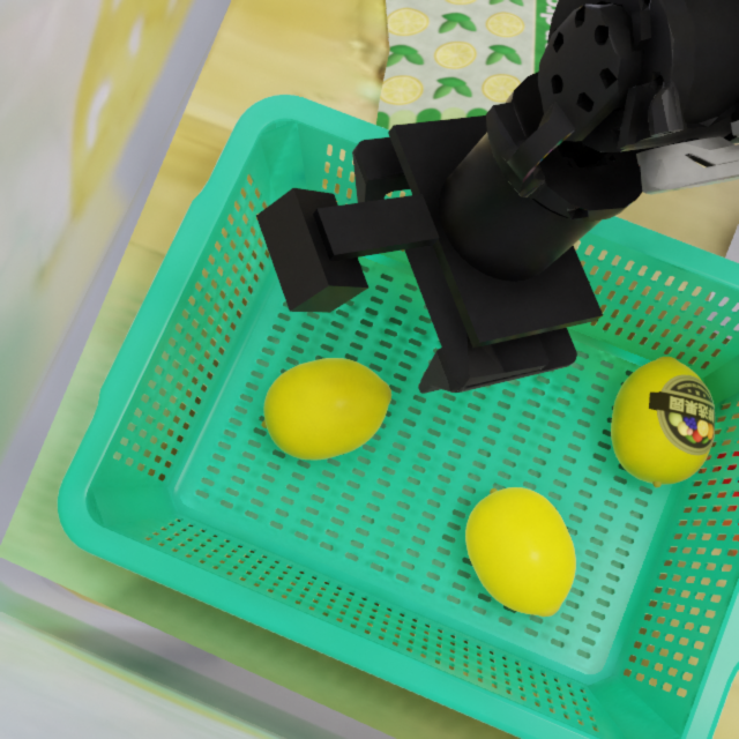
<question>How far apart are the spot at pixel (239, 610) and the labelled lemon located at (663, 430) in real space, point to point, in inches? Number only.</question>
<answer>9.8</answer>
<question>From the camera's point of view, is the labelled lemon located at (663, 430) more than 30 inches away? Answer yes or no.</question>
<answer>No</answer>
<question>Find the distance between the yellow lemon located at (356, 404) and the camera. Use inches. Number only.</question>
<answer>25.6</answer>
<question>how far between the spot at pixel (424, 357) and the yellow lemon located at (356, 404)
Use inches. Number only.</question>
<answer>3.0</answer>
